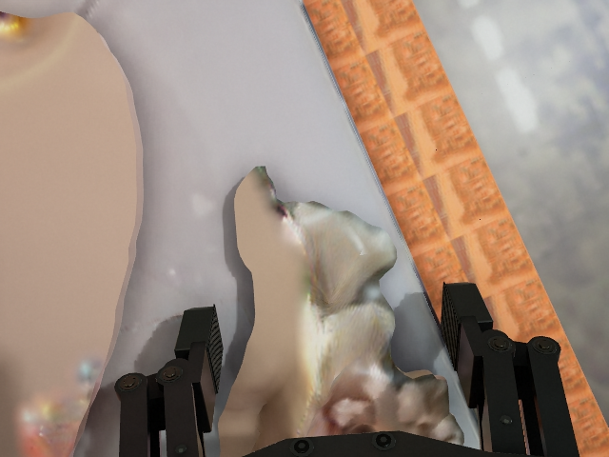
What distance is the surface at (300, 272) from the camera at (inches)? About 7.0 in.
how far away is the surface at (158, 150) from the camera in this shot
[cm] About 18.5 cm.
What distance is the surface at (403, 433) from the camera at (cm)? About 12.7 cm.
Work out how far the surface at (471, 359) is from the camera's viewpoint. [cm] About 15.0 cm.
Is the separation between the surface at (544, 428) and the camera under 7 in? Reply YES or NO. YES.
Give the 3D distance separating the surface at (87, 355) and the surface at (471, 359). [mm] About 103 mm.
